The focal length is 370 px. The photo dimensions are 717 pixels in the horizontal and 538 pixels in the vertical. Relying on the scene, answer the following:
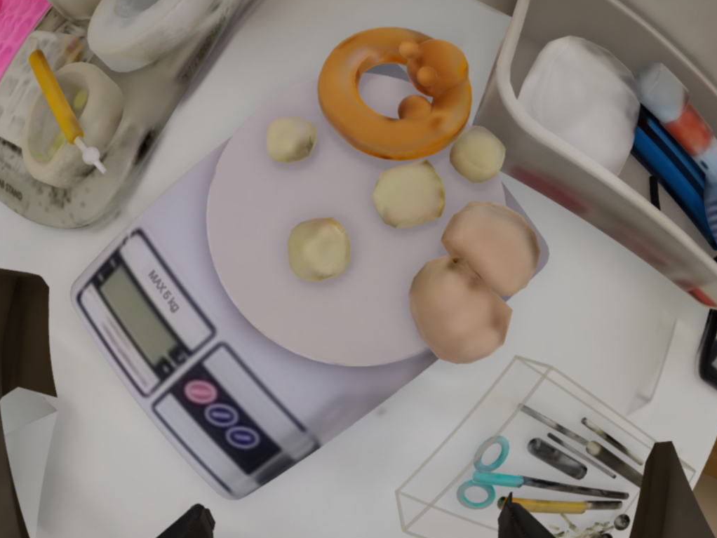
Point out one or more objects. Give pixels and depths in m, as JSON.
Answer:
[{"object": "orange ring", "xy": [443, 74], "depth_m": 0.123}, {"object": "clear tool organizer", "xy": [440, 473], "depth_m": 0.141}]

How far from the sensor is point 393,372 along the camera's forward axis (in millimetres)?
151

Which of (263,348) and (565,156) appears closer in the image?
(565,156)

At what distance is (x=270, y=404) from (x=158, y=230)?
0.093m

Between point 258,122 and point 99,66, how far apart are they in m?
0.119

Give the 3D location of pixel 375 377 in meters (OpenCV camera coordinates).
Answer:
(0.007, 0.046, 0.150)

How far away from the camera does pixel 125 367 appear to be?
145mm

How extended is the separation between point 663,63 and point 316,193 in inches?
8.13

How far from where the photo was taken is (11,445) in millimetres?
100

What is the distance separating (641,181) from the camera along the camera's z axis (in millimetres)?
174

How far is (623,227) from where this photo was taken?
14.9 centimetres

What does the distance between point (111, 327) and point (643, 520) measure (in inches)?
7.43

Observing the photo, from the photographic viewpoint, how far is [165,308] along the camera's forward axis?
0.483 feet

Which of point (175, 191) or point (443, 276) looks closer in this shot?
point (443, 276)

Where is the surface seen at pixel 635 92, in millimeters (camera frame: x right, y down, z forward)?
(145, -95, 138)

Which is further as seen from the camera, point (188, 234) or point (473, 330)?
point (188, 234)

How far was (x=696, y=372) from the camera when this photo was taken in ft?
0.562

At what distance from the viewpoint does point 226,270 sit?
0.455 ft
